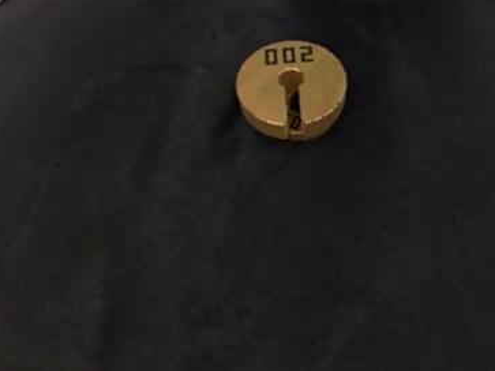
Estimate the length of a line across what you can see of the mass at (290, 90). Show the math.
Physical size ≈ 5.0 cm
Endpoints: (236, 90), (346, 90)
Apparent size = 346 - 236 = 110 px
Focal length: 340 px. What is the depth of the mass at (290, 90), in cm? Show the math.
Depth = focal length · physical size / apparent size = 340 · 5.0 / 110 = 15.5 cm
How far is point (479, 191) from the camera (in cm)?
14.2
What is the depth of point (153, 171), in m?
0.161
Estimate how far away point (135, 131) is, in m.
0.174
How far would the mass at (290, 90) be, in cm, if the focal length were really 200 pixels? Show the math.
Depth = focal length · physical size / apparent size = 200 · 5.0 / 110 = 9.1 cm
